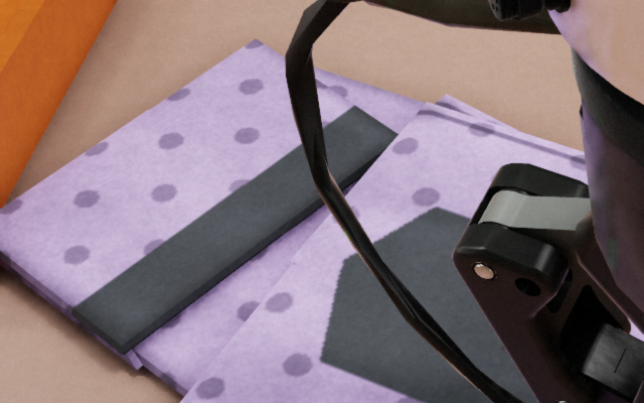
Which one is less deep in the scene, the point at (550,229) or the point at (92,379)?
the point at (550,229)

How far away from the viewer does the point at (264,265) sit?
about 19.7 inches

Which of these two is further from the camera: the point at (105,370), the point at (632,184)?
the point at (105,370)

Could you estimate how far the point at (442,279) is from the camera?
about 18.7 inches

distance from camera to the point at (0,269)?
about 20.4 inches

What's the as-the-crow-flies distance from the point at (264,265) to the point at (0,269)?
about 3.4 inches

